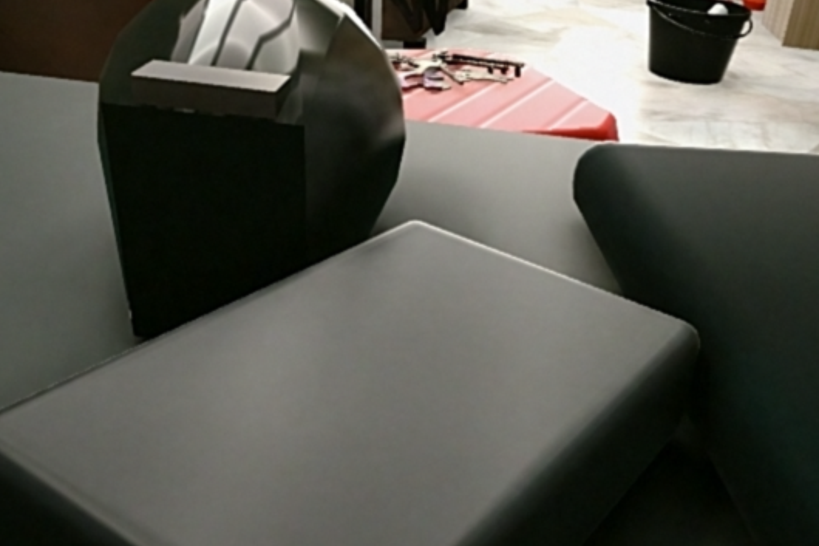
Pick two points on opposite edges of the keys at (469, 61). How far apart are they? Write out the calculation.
True span ≈ 8.9 cm
Opposite edges: (432, 56), (520, 69)
Span in pixels = sqrt((520 - 432)^2 + (69 - 56)^2) = 89 px
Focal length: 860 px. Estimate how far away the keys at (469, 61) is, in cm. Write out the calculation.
Depth = focal length * true span / span in pixels = 860 * 8.9 / 89 = 86.0 cm
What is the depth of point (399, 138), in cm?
20.3
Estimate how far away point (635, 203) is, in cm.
20.0
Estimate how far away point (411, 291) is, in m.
0.146
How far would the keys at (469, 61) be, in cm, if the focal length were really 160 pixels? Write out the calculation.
Depth = focal length * true span / span in pixels = 160 * 8.9 / 89 = 16.0 cm
